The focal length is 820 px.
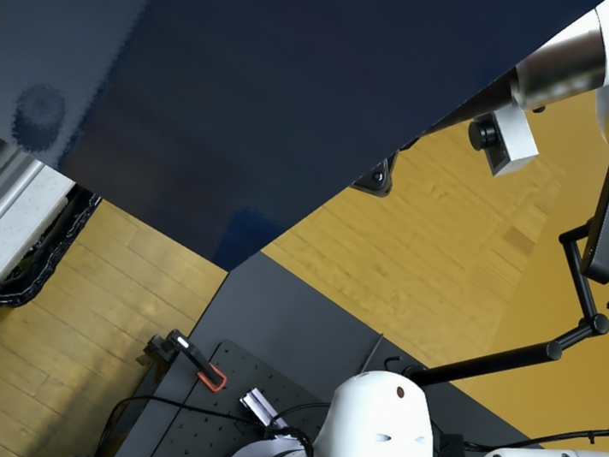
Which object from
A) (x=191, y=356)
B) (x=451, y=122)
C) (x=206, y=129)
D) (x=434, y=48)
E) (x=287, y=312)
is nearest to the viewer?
(x=434, y=48)

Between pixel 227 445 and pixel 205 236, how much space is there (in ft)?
2.23

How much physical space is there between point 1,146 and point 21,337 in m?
0.77

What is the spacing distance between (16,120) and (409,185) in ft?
6.39

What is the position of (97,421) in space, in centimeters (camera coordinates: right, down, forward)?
(-47.4, 44.1, 190.4)

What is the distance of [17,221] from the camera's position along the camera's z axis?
1103mm

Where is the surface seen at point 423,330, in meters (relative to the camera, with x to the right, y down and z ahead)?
(0.335, 0.287, 2.291)

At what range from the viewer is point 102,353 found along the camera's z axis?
194.8 cm

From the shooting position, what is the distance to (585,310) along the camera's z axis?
1.03 meters

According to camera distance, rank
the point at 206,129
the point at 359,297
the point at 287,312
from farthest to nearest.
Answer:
the point at 359,297 → the point at 287,312 → the point at 206,129

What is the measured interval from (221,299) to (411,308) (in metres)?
1.16

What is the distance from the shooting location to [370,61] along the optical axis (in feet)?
1.04

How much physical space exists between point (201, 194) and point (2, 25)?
0.14 m

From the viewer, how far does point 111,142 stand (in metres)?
0.48

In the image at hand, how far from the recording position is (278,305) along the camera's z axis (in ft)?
4.11

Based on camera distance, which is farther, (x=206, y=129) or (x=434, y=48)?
(x=206, y=129)

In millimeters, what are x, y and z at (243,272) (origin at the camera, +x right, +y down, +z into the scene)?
(-92, 67, 1246)

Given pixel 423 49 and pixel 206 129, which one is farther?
pixel 206 129

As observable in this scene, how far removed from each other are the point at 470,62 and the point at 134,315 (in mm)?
1789

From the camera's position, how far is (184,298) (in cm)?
205.7

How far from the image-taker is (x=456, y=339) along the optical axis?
232.4cm

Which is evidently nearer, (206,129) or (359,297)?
(206,129)

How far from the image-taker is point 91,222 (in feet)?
6.63
